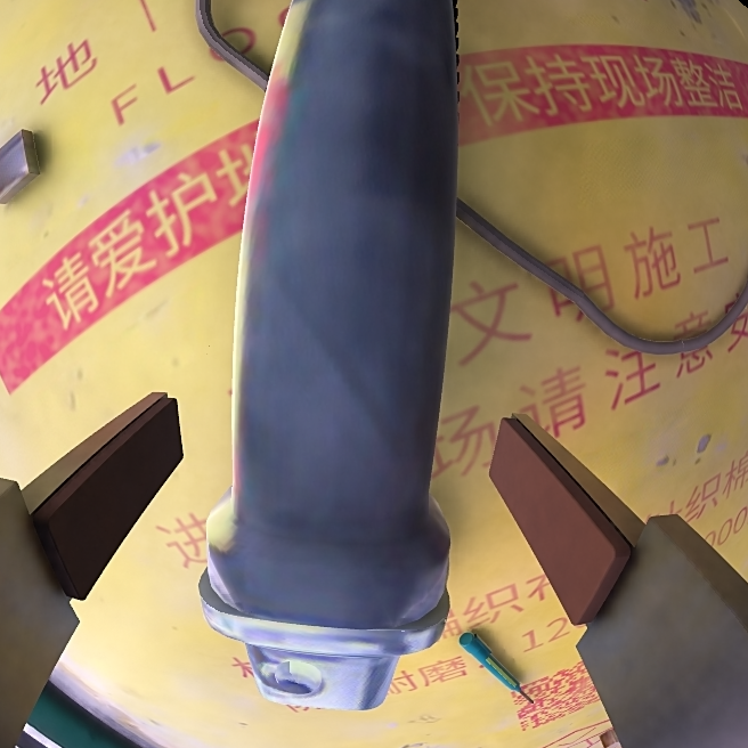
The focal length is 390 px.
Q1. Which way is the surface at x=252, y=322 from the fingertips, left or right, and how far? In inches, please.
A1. Left: 0.7 in

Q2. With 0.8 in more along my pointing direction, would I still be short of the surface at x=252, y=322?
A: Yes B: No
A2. B

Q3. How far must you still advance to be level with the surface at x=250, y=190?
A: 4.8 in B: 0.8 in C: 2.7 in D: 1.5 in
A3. B

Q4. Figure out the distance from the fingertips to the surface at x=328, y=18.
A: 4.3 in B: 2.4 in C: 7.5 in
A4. A

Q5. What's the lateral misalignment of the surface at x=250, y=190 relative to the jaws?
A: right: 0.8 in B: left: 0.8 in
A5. B

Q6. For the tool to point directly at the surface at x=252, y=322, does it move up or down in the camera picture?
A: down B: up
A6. B

